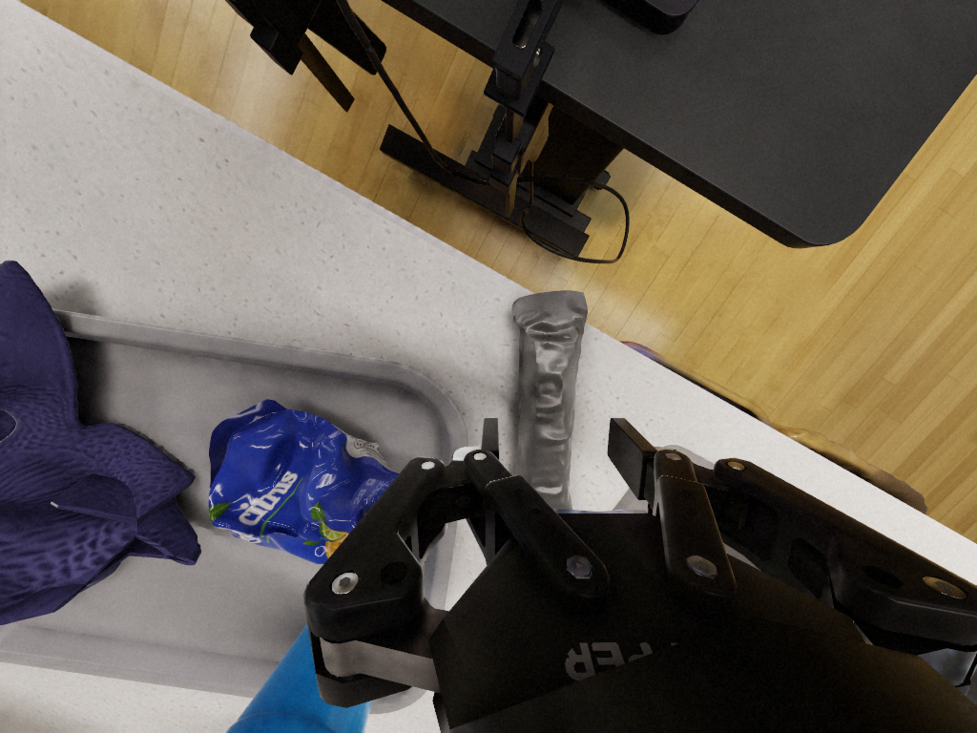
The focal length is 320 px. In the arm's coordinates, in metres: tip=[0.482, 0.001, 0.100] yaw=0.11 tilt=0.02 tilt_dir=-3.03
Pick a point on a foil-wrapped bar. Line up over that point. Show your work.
Foil-wrapped bar: at (557, 345)
Going straight down, the gripper lands at: (542, 408)
Offset right in the picture ≈ 0.007 m
Offset up in the picture ≈ 0.039 m
Picture right, in the arm's axes = (cos(yaw), sin(yaw)) = (cos(0.11), sin(0.11)) = (0.994, 0.110)
Picture up, in the arm's axes = (-sin(yaw), cos(yaw)) = (-0.110, 0.994)
Move = offset right × picture right + offset up × picture up = 0.007 × (0.994, 0.110) + 0.039 × (-0.110, 0.994) = (0.003, 0.040) m
Goal = tip + move = (0.482, 0.001) + (0.003, 0.040) = (0.485, 0.041) m
Distance to move = √(0.003² + 0.040²) = 0.040 m
Lined up before moving (within 0.02 m)? 0.040 ≥ 0.02, so no
